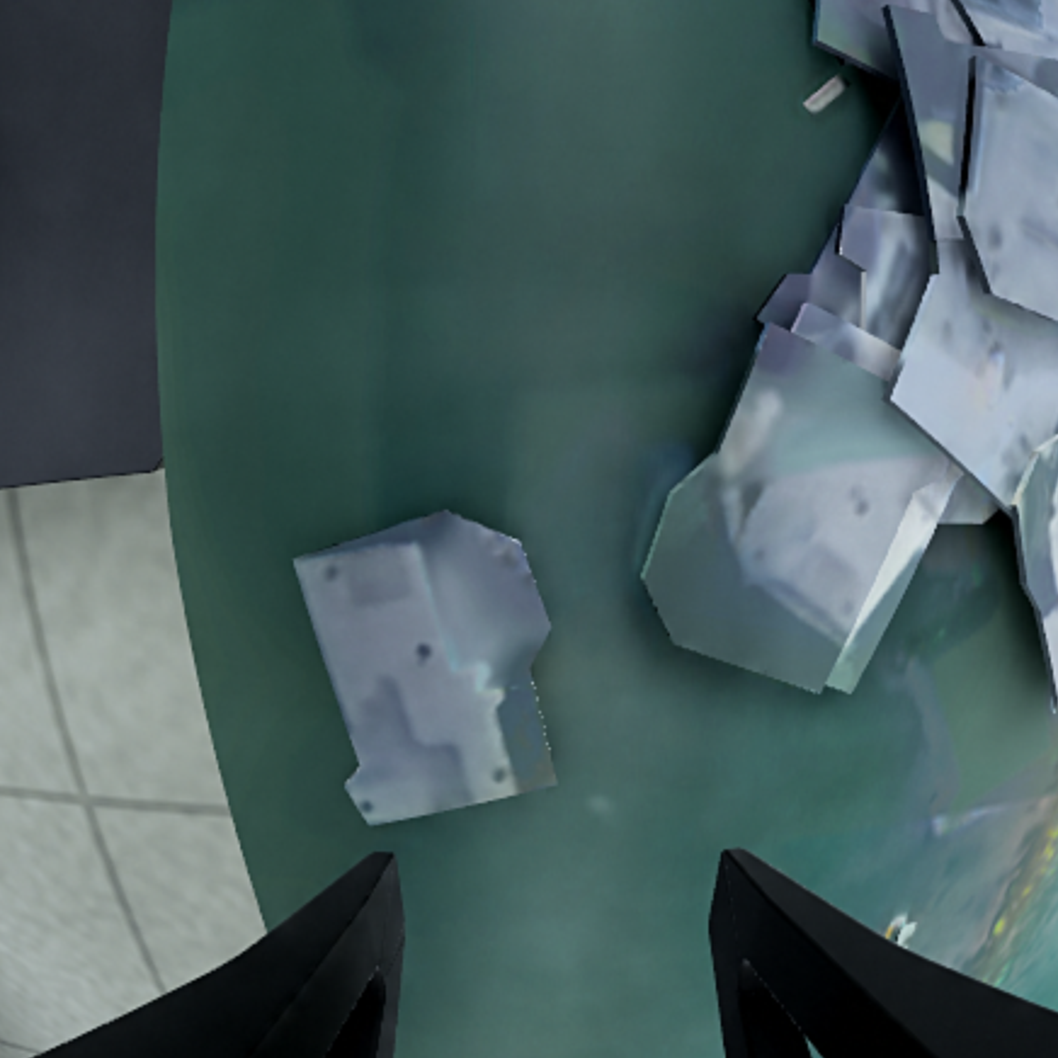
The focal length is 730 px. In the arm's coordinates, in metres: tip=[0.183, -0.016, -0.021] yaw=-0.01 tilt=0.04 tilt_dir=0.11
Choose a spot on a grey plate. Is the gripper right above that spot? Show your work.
Grey plate: at (406, 663)
Where the gripper would land: (543, 756)
Error right in the image ≈ -0.022 m
Error up in the image ≈ 0.017 m
Image right, in the arm's axes = (cos(yaw), sin(yaw)) = (cos(-0.01), sin(-0.01)) = (1.000, -0.010)
Image up, in the arm's axes = (-sin(yaw), cos(yaw)) = (0.010, 1.000)
Move = error right * image right + error up * image up = -0.022 * (1.000, -0.010) + 0.017 * (0.010, 1.000) = (-0.022, 0.017) m
Goal = tip + move = (0.183, -0.016) + (-0.022, 0.017) = (0.161, 0.001) m
Length of the move = sqrt((-0.022)^2 + 0.017^2) = 0.028 m
Lined up (within 0.02 m)? 0.028 >= 0.02, so no
